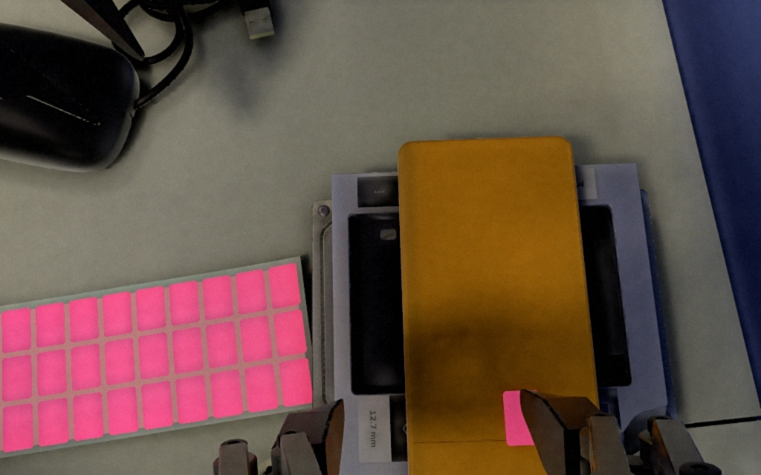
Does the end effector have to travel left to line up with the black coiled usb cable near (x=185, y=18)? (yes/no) Yes.
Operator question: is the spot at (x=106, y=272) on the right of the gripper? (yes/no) No.
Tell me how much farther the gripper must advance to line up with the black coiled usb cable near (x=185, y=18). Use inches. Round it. 4 in.
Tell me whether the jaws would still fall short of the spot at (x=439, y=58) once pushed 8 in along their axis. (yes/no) No.
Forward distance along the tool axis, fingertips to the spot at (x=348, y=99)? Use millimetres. 108 mm.
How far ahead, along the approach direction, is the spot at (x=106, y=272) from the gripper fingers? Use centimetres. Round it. 8 cm.
